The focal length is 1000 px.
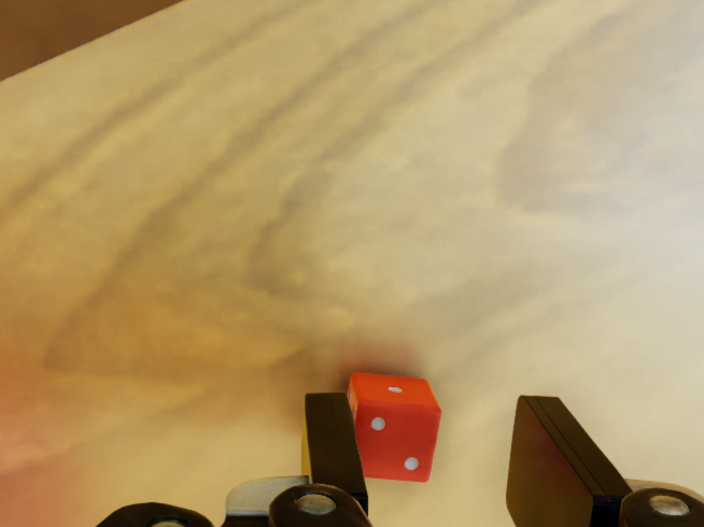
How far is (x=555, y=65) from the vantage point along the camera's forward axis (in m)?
0.179

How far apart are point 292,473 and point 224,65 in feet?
0.258

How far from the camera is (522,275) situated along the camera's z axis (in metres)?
0.188

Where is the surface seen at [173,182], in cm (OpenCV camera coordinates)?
(-3.1, -1.4, 17.7)

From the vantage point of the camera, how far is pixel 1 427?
0.185 meters

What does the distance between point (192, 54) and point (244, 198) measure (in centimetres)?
2.6

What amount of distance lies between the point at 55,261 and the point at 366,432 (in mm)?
64

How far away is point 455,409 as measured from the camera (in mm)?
194

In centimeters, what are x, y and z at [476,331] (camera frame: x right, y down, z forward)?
(2.3, 1.3, 19.0)

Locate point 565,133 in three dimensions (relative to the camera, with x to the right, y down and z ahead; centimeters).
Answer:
(3.8, -2.3, 18.2)

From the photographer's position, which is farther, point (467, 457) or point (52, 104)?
point (467, 457)

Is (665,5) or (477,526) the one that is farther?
(477,526)

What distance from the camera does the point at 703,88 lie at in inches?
7.18

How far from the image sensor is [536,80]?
0.179 m

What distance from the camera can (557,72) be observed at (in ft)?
0.587

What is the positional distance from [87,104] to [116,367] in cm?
4.8

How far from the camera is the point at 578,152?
0.183 meters

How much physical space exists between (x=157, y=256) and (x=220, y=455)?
0.041 m

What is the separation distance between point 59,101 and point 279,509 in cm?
8.7

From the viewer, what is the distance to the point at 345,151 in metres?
0.179
